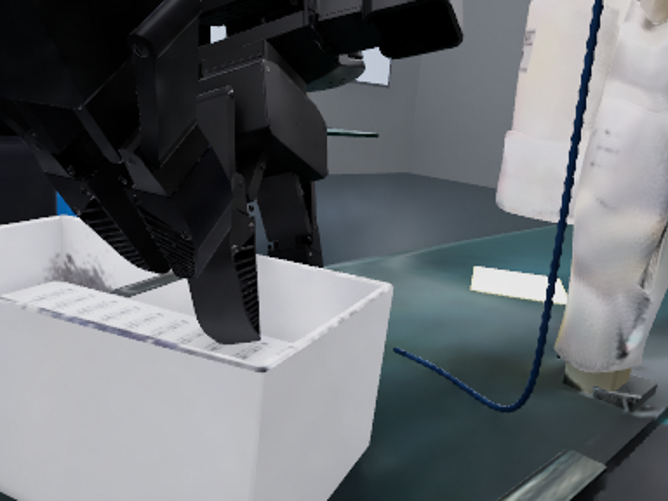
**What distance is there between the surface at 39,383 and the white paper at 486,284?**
roughly 484 mm

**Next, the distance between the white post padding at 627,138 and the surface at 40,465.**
roughly 346 mm

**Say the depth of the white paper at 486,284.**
roughly 625 mm

